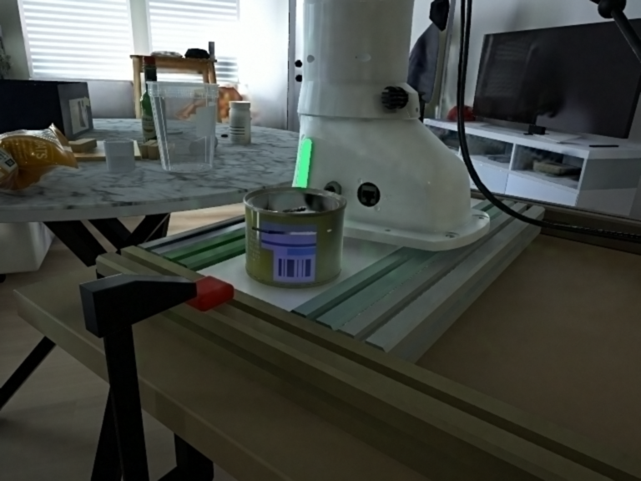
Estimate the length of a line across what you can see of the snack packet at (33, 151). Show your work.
True size ≈ 6.7 cm
Opposite edges: (30, 130), (39, 181)
Size in the image = √((39 − 30)² + (181 − 130)²) = 52 px
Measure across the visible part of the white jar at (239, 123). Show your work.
True size ≈ 8.1 cm
Opposite edges: (239, 108), (240, 145)
Size in the image = √((240 − 239)² + (145 − 108)²) = 37 px
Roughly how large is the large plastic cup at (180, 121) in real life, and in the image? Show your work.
True size ≈ 14.1 cm
Opposite edges: (179, 172), (182, 81)
Size in the image = √((182 − 179)² + (172 − 81)²) = 91 px
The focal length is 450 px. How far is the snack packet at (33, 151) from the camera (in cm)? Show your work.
Depth = focal length × true size / size in the image = 450 × 6.7 / 52 = 58.0 cm
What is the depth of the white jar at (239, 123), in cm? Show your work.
Depth = focal length × true size / size in the image = 450 × 8.1 / 37 = 98.5 cm
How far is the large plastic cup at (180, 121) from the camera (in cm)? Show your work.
Depth = focal length × true size / size in the image = 450 × 14.1 / 91 = 69.7 cm
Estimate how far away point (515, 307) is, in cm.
40.9
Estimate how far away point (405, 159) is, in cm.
41.4
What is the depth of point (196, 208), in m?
0.61
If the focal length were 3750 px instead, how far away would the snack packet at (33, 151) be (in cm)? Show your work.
Depth = focal length × true size / size in the image = 3750 × 6.7 / 52 = 483.2 cm
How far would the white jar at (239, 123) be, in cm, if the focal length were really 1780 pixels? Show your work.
Depth = focal length × true size / size in the image = 1780 × 8.1 / 37 = 389.7 cm
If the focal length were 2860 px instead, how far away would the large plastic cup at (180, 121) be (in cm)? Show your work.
Depth = focal length × true size / size in the image = 2860 × 14.1 / 91 = 443.1 cm
